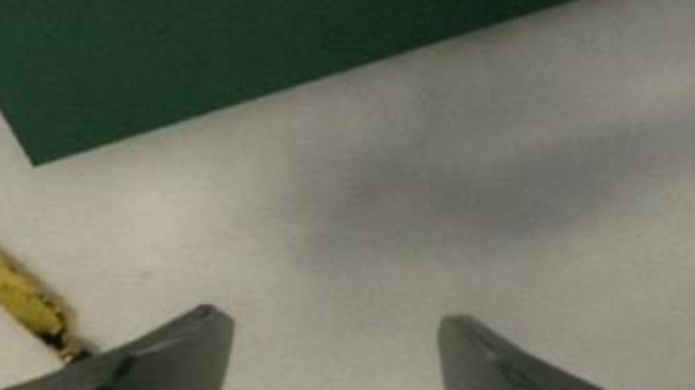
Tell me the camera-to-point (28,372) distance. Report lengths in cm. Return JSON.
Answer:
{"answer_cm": 21.6}
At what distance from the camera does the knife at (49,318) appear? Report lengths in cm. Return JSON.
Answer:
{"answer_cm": 19.8}
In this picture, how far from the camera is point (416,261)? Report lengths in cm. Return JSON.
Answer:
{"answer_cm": 19.1}
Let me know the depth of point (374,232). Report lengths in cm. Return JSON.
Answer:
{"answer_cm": 18.8}
